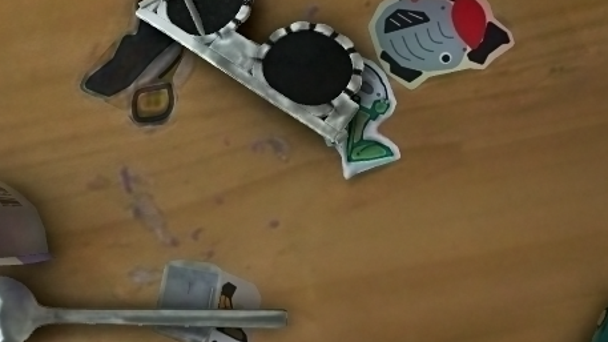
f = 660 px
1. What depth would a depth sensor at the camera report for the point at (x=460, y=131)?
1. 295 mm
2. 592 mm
1
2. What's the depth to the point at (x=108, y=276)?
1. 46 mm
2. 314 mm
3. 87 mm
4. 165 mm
2
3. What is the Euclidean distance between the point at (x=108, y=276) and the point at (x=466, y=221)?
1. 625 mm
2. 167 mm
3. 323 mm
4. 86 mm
2
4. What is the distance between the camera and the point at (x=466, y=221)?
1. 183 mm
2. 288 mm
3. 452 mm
2
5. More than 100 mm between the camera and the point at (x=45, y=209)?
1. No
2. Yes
2
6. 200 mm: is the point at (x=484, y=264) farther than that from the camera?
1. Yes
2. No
1
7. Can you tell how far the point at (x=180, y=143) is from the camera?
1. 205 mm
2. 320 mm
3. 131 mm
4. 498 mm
2
